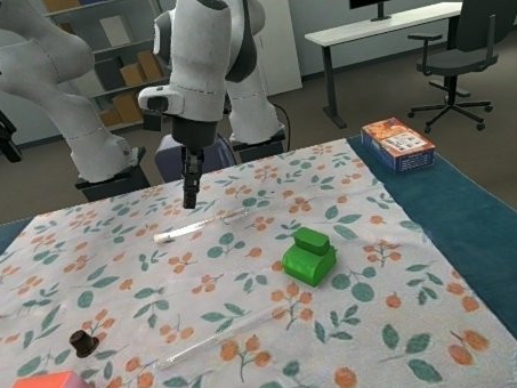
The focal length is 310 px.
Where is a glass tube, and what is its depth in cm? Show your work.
Position in the image: (224, 217)
Edges: (156, 239), (248, 210)
Apparent size = √((248 − 156)² + (239 − 210)²) = 96 px
Real size ≈ 19.8 cm
Distance = focal length × real size / apparent size = 310 × 19.8 / 96 = 63.9 cm
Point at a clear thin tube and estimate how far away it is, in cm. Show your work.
Position in the image: (228, 333)
Edges: (153, 368), (295, 300)
Apparent size = √((295 − 153)² + (368 − 300)²) = 157 px
Real size ≈ 20.9 cm
Distance = focal length × real size / apparent size = 310 × 20.9 / 157 = 41.3 cm
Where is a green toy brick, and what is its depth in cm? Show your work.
Position in the image: (308, 245)
Edges: (299, 279), (322, 233)
Apparent size = √((322 − 299)² + (279 − 233)²) = 51 px
Real size ≈ 8.3 cm
Distance = focal length × real size / apparent size = 310 × 8.3 / 51 = 50.5 cm
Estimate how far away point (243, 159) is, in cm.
99.8
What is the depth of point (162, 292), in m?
0.537
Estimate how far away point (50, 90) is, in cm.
80.9
